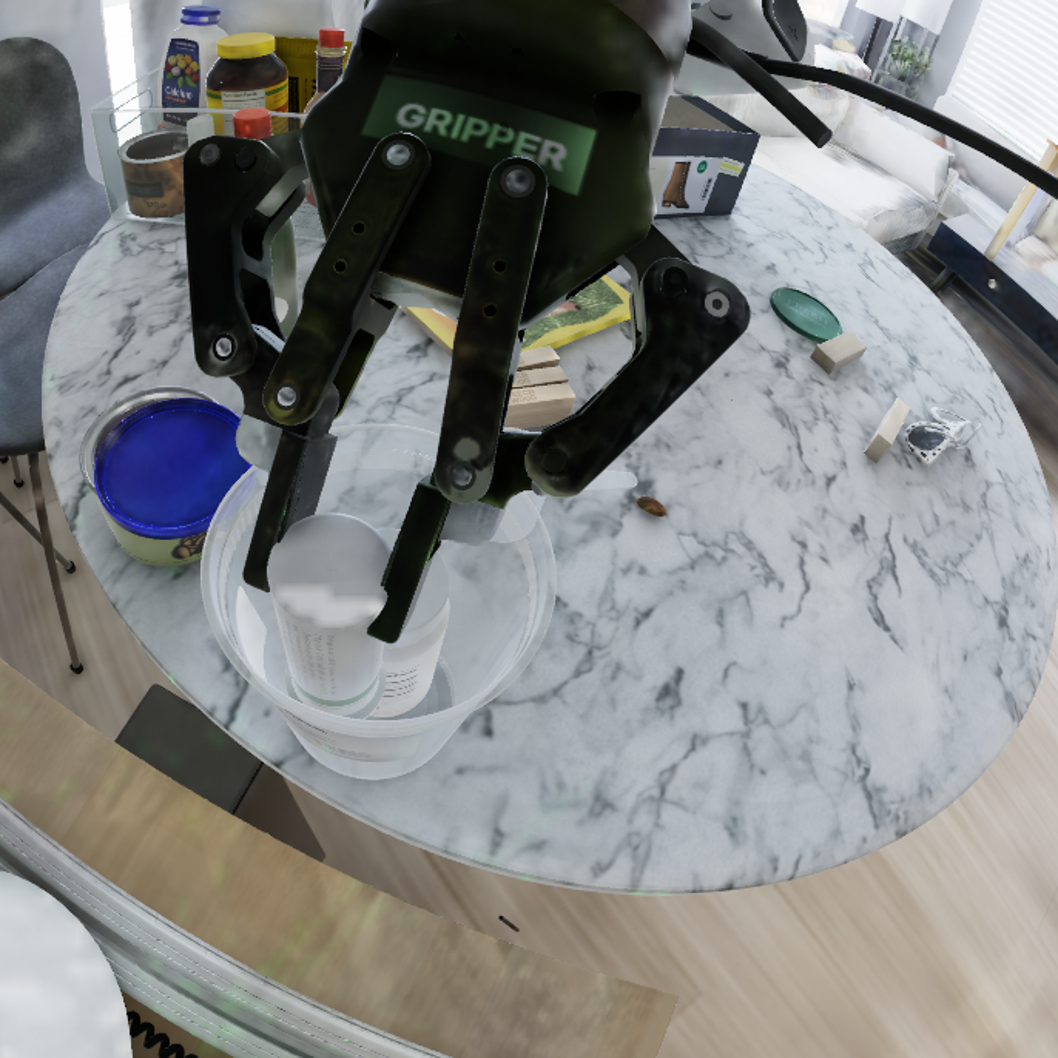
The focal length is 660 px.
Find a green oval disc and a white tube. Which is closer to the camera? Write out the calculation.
Green oval disc: pixel (816, 326), depth ~ 57.1 cm
White tube: pixel (324, 608), depth ~ 13.7 cm
Comparison: 13.7 < 57.1
Closer to the camera: white tube
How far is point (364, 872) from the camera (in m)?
0.89
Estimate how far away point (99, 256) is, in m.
0.53
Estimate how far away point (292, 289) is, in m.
0.43
